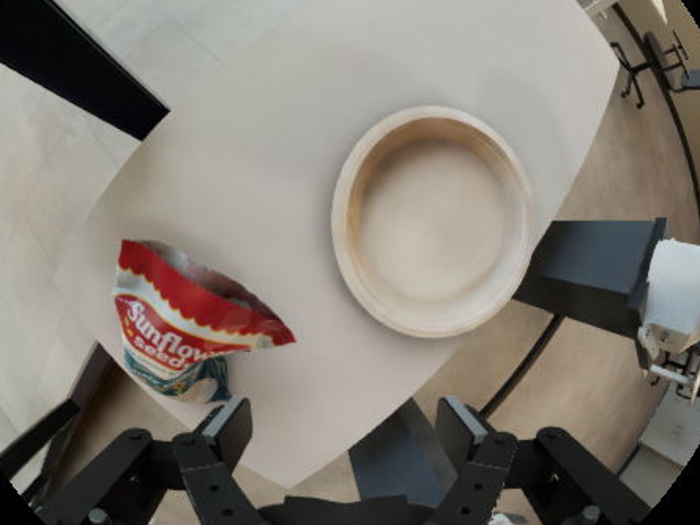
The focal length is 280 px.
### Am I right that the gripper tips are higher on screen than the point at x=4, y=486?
yes

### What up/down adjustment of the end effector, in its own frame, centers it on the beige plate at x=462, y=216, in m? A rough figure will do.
0.12 up

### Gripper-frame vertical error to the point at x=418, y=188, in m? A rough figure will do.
0.14 up

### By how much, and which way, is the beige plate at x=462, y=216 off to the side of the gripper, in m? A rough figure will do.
0.12 right

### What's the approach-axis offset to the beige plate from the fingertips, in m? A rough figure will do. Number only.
0.14

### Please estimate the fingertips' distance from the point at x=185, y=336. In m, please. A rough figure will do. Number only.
0.11

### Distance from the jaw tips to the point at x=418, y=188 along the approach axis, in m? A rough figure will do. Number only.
0.13

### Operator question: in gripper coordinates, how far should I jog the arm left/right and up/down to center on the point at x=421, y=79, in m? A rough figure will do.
0.08 right / 0.26 up

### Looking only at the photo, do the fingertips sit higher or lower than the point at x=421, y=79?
lower

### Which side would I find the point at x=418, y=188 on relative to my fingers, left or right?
right

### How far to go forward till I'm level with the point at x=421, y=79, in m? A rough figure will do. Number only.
0.12

